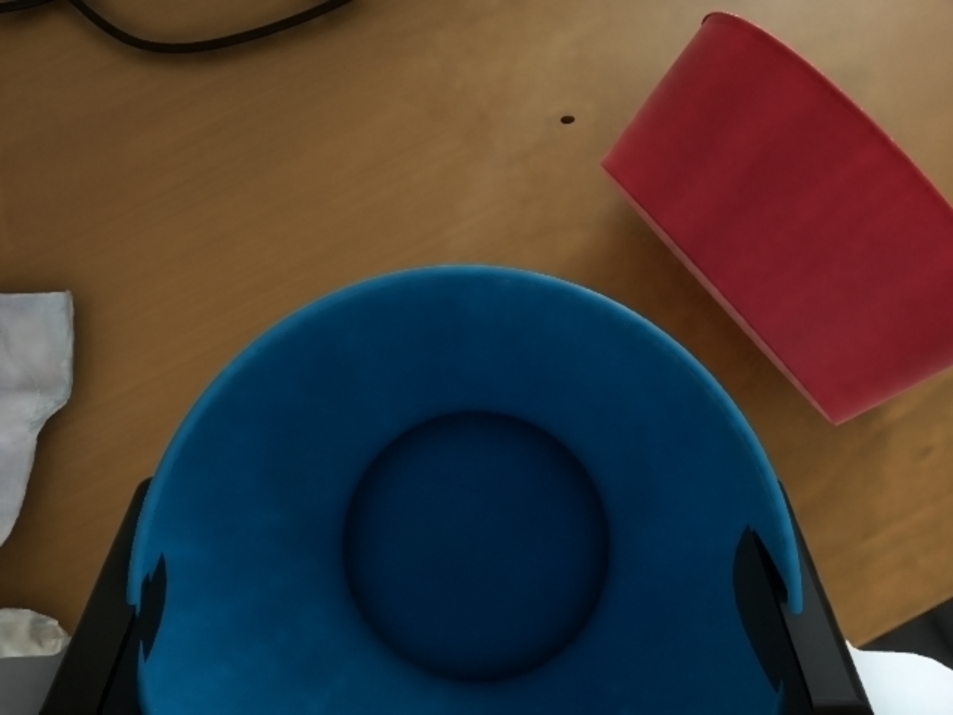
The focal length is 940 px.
Prompt: Quick one: lateral offset from the jaws to the black cable at (112, 30) (centimetres)?
Response: left: 12.1

Prompt: How far away along the pointing direction is the black cable at (112, 30) from the gripper fingertips (centimetres)? Just the number.
Response: 22.1

